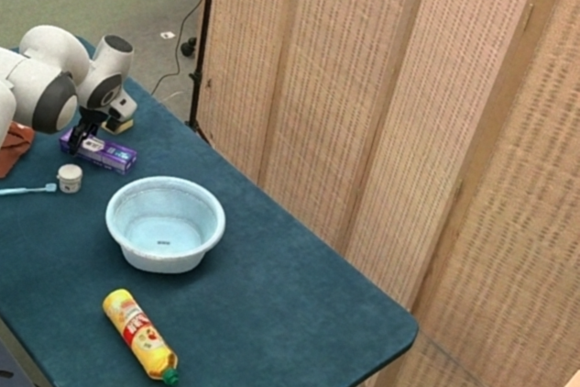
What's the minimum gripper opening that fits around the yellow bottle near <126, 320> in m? 0.06
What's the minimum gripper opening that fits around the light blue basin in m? 0.25
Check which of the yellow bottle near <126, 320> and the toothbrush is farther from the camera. toothbrush
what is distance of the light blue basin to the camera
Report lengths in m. 1.90
